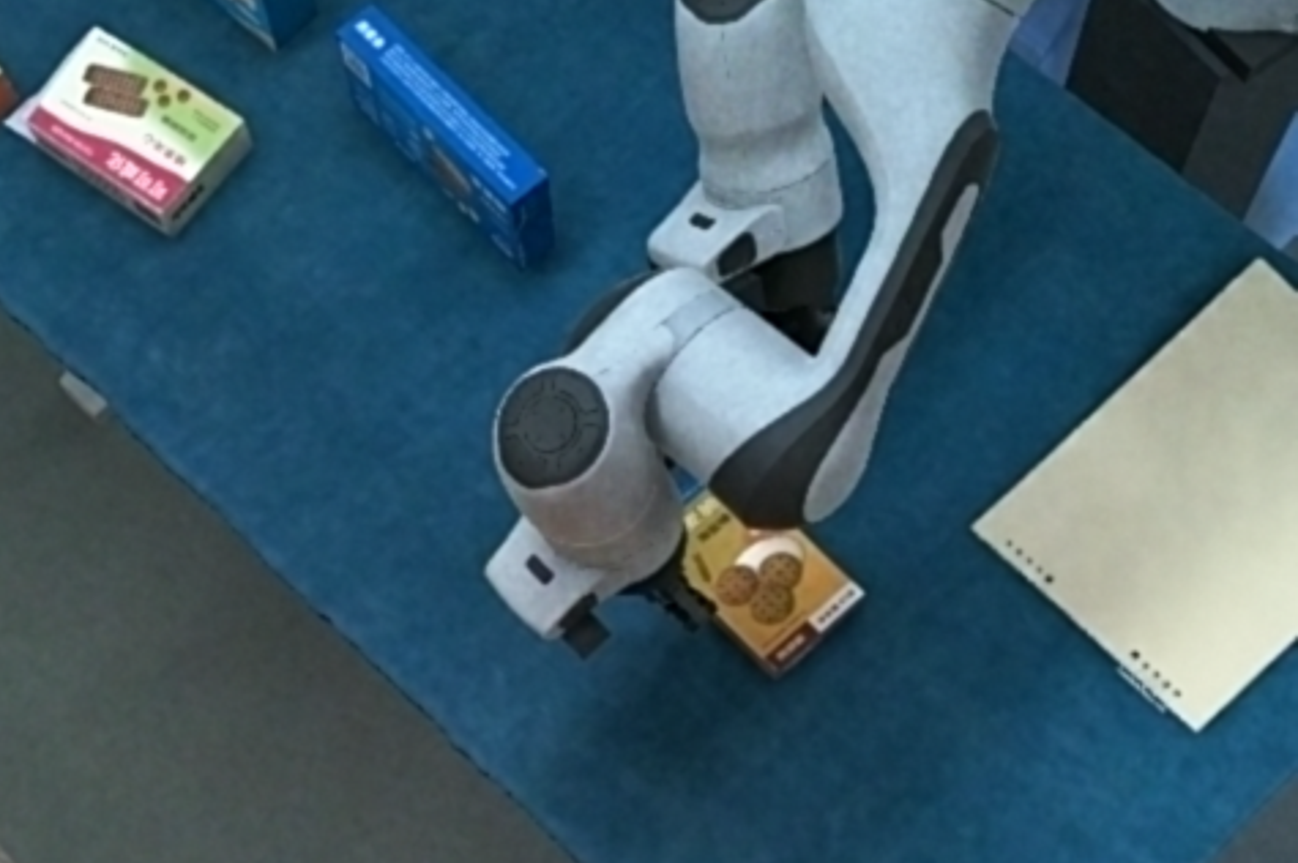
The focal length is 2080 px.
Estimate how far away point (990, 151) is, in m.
1.135
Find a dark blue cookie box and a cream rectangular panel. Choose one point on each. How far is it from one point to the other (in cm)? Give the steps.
Dark blue cookie box: at (405, 80), depth ≈ 159.2 cm
Cream rectangular panel: at (1184, 585), depth ≈ 149.5 cm
Gap in the image plane ≈ 68.3 cm
Depth gap = 159.2 - 149.5 = 9.7 cm
Total distance = sqrt(gap in the image plane^2 + depth gap^2) = sqrt(68.3^2 + 9.7^2) = 69.0 cm
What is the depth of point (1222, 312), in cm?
154.3
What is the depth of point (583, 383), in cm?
117.4
